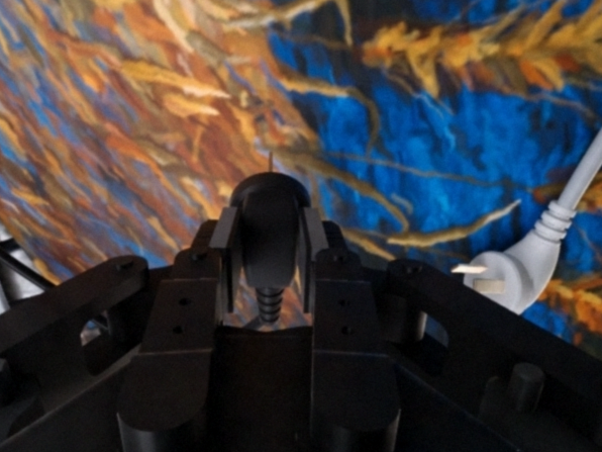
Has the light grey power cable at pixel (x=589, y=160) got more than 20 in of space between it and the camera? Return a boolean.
False
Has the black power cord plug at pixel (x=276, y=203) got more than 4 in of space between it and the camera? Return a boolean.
True
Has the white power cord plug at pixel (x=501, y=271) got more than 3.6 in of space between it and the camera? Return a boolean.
True
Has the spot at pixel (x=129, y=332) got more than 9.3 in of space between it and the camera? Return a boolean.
False
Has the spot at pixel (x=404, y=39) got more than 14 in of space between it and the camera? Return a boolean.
False
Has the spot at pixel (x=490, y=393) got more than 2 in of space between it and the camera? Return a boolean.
True
